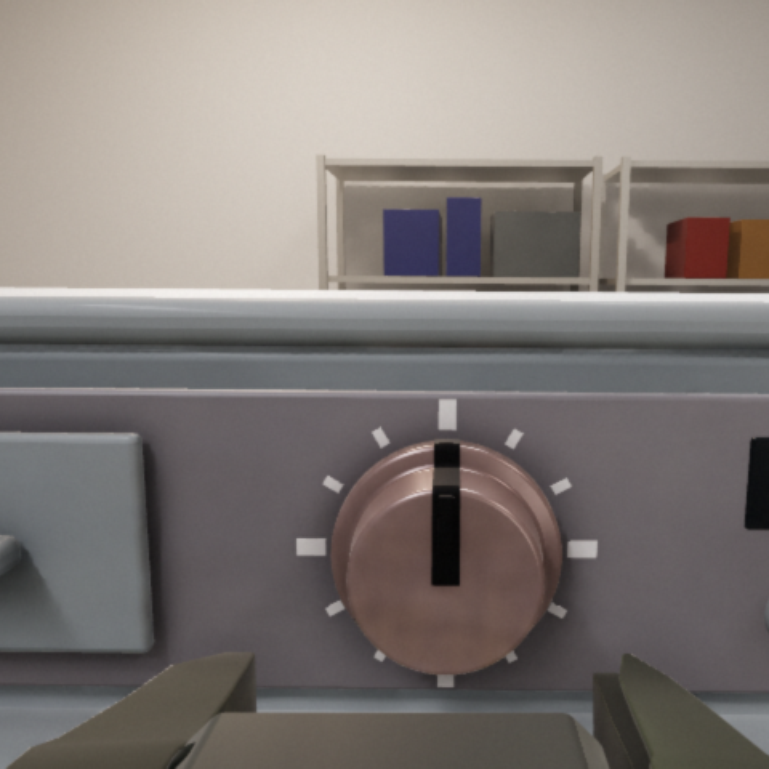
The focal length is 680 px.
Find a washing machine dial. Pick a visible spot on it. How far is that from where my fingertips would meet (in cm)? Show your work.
Where the fingertips would meet: pixel (420, 698), depth ≈ 11.1 cm
Washing machine dial: pixel (458, 585), depth ≈ 13.2 cm
Ahead = object depth - fingertip depth = 13.2 - 11.1 = 2.1 cm
Right of the fingertips ≈ 0.7 cm
Down from the fingertips ≈ -1.2 cm
Straight-line distance = √(ahead² + right² + down²) = √(2.1² + 0.7² + (-1.2)²) = 2.5 cm
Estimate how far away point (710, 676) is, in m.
0.155
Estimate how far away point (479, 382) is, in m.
0.148
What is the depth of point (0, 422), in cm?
14.7
